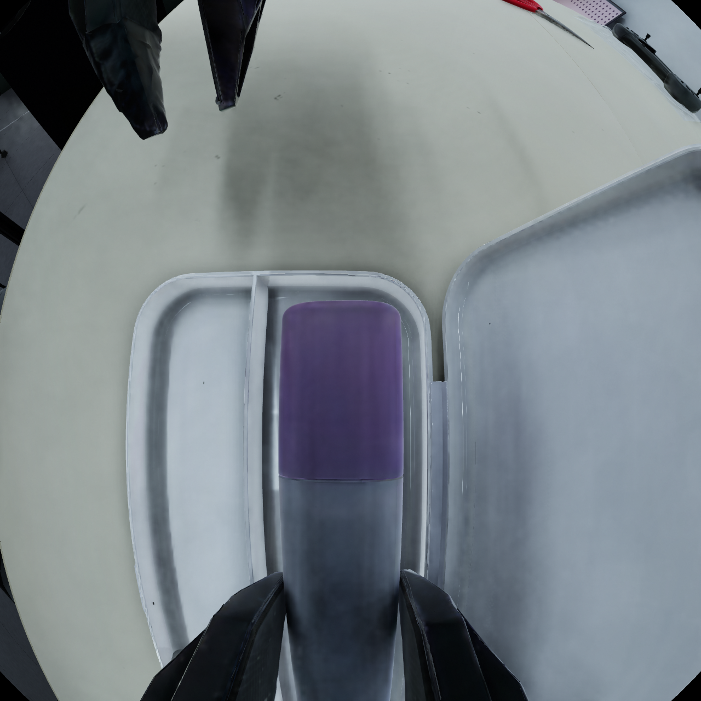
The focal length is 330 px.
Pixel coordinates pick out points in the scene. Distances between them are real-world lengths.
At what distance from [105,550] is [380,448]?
4.60 inches

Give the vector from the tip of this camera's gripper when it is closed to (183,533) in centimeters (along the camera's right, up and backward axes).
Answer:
(-5.3, -0.5, -2.2)

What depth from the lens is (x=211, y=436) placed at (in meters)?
0.095

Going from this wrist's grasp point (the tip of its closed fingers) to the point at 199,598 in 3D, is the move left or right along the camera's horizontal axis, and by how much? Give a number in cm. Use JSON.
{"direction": "left", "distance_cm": 5.0}

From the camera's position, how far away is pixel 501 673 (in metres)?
0.029

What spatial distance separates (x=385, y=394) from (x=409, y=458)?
44 millimetres

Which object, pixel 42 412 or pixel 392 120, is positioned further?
pixel 392 120

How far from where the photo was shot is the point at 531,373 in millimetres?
67

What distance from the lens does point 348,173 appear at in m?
0.119

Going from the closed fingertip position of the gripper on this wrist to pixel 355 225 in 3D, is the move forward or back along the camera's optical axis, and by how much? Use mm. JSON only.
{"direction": "forward", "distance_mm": 48}

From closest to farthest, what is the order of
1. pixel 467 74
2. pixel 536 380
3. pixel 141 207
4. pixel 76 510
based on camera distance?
pixel 536 380, pixel 76 510, pixel 141 207, pixel 467 74

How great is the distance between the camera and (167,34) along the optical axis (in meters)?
0.148

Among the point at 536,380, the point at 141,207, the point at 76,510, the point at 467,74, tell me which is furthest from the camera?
the point at 467,74

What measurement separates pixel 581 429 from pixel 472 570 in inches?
1.92

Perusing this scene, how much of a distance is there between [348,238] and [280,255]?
2.5 cm

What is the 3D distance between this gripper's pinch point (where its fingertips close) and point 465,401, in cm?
5.6

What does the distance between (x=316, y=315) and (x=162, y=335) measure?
67 millimetres

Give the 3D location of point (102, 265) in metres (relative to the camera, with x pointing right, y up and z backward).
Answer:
(-0.103, 0.035, -0.105)

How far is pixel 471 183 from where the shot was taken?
12.3 cm

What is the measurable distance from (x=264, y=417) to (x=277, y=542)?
0.041 metres

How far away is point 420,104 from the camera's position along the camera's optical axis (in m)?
0.133

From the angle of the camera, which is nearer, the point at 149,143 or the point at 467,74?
the point at 149,143

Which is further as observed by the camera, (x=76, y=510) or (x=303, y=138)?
(x=303, y=138)

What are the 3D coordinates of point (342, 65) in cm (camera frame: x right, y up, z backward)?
(-0.5, 16.2, -13.7)

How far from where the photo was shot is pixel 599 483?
48mm

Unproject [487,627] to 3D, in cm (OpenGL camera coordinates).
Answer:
(3.7, -7.5, -6.1)

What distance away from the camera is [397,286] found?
90mm
